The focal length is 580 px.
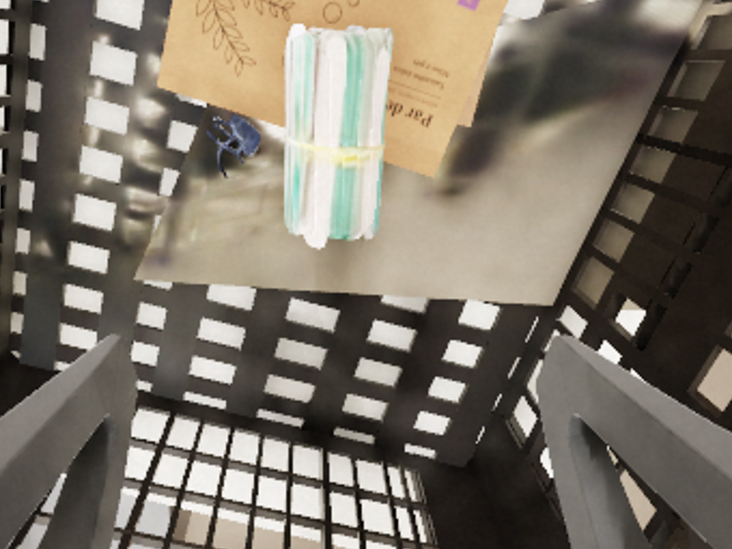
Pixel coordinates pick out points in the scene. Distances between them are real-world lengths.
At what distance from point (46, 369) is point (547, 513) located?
0.344 metres

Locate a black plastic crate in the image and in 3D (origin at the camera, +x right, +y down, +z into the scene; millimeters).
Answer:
(653,169), at (173, -63, 380)

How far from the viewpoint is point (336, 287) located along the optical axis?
1.268ft

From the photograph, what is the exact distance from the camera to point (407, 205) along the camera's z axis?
1.224 feet

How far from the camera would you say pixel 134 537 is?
0.290m

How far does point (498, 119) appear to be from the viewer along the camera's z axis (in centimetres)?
36.1

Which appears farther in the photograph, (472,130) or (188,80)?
(472,130)

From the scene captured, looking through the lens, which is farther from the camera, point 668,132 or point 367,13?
point 668,132

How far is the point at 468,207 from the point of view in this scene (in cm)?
37.7

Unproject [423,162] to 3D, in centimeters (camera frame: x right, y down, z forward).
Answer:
(3.3, -6.7, 36.2)

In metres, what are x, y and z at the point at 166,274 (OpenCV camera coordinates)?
(-0.132, 0.000, 0.372)

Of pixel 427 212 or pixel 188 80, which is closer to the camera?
pixel 188 80

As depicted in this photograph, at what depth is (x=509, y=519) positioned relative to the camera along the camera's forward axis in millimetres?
378

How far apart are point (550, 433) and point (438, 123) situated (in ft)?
0.886

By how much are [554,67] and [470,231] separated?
103 mm

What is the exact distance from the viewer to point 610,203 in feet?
1.233

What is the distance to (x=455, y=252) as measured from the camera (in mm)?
386

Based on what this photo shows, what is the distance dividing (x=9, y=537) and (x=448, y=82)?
328 mm
